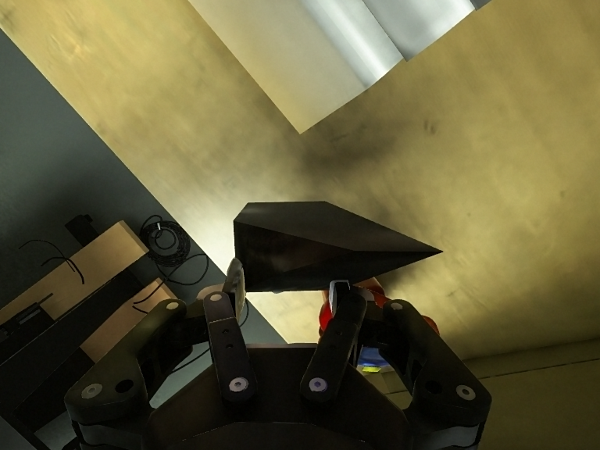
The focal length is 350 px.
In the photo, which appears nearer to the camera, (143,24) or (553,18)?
(143,24)

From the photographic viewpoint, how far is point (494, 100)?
391 mm

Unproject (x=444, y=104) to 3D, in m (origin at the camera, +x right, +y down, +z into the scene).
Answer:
(0.161, -0.134, 0.388)

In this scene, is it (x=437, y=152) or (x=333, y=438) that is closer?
(x=333, y=438)

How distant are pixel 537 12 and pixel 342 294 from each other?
16.02 inches

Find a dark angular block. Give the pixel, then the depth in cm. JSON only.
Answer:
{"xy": [283, 231], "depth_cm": 17.1}

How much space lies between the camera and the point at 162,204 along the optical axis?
0.391 metres

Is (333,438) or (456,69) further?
(456,69)

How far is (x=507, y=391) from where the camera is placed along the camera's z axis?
1.285 feet

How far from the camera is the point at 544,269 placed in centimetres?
43.7

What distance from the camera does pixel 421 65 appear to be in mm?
378

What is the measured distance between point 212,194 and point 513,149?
0.351 m

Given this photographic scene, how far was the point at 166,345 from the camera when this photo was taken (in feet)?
0.540

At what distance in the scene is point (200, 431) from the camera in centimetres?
10.3

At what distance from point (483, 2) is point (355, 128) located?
1.161 ft

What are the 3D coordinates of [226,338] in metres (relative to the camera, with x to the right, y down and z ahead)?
(-0.028, 0.043, 0.132)

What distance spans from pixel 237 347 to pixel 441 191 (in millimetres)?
348

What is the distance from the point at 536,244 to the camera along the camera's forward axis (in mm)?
429
